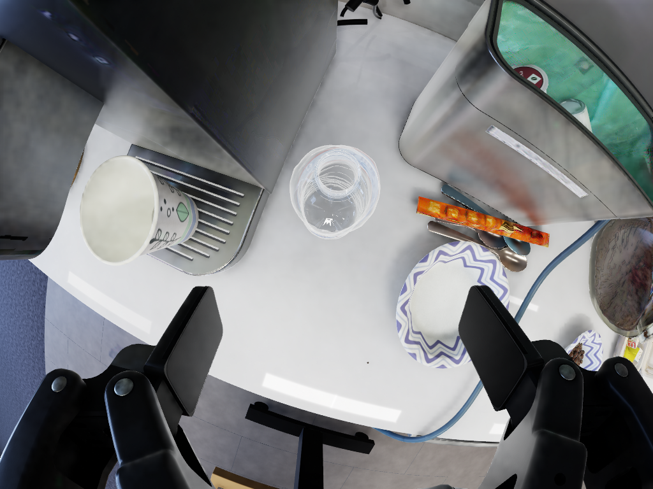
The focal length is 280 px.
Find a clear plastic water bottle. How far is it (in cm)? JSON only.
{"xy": [328, 197], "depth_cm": 15.6}
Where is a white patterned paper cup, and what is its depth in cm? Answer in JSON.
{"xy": [113, 193], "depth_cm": 21.4}
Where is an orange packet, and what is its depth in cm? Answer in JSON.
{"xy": [513, 230], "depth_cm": 30.9}
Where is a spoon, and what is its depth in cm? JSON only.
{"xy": [464, 201], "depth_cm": 32.2}
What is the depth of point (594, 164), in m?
0.14
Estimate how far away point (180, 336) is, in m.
0.06
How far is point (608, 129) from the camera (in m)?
0.18
